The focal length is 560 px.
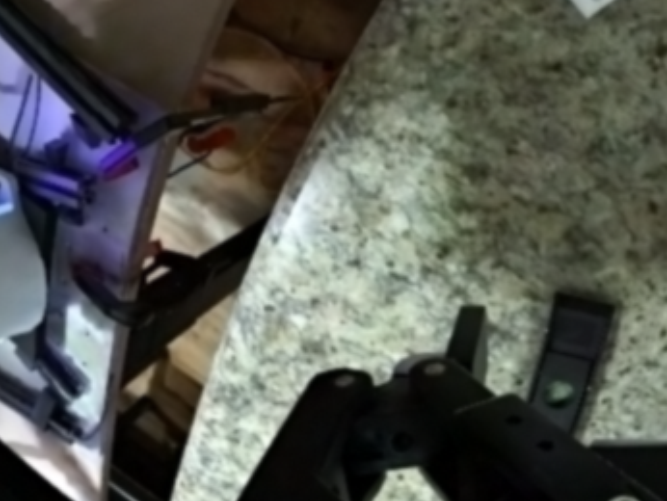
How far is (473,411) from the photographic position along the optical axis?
0.292ft

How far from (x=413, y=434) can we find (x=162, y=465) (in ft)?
6.178

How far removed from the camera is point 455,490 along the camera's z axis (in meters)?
0.107

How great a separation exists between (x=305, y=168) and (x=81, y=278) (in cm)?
26.0

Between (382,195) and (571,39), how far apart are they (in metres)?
0.147

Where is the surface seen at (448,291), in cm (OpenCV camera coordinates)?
(7.3, 2.6, 34.9)

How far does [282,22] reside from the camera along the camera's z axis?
122.0 centimetres

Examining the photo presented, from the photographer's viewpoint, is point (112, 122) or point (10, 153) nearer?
point (112, 122)

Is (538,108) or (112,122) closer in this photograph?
(538,108)

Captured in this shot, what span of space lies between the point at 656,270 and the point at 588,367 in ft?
0.245

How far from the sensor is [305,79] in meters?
1.239

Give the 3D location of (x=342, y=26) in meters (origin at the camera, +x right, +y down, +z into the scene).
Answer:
(-0.002, -0.491, 1.173)

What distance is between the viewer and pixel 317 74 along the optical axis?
1.225m

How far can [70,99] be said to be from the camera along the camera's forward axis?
1.406ft

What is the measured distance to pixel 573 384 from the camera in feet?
1.048

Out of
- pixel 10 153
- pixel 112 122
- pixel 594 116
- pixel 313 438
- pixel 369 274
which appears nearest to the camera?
pixel 313 438

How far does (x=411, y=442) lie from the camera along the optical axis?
114mm

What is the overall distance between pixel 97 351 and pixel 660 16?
55.6cm

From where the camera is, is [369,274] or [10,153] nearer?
[369,274]

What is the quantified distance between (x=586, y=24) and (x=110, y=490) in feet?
4.583

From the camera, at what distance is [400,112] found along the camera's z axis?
12.89 inches

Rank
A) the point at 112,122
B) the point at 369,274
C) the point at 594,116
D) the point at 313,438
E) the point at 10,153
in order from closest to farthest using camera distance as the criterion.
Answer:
1. the point at 313,438
2. the point at 594,116
3. the point at 369,274
4. the point at 112,122
5. the point at 10,153

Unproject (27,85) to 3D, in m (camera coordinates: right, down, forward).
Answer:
(-0.296, -0.153, 0.466)
